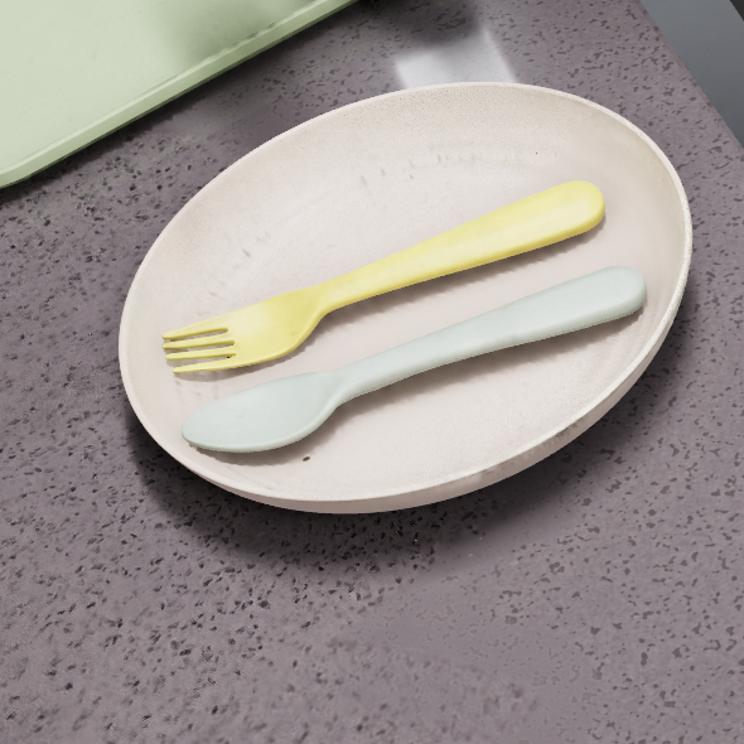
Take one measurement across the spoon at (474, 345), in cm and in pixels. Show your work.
True span ≈ 15.7 cm
Endpoints: (189, 442), (646, 288)
Span in pixels = √((646 − 189)² + (442 − 288)²) = 482 px
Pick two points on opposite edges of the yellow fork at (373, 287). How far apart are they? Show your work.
True span ≈ 15.2 cm
Endpoints: (181, 360), (603, 201)
Span in pixels = √((603 − 181)² + (360 − 201)²) = 451 px
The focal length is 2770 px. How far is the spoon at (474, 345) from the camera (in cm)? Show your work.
Distance from the camera = focal length × true span ÷ span in pixels = 2770 × 15.7 ÷ 482 = 90.2 cm
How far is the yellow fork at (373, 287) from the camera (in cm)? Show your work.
Distance from the camera = focal length × true span ÷ span in pixels = 2770 × 15.2 ÷ 451 = 93.4 cm
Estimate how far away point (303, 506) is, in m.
0.854
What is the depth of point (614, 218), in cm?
93.8
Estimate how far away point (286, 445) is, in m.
0.904
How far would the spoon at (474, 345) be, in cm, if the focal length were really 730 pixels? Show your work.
Distance from the camera = focal length × true span ÷ span in pixels = 730 × 15.7 ÷ 482 = 23.8 cm
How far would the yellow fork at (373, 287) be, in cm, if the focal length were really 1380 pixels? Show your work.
Distance from the camera = focal length × true span ÷ span in pixels = 1380 × 15.2 ÷ 451 = 46.5 cm
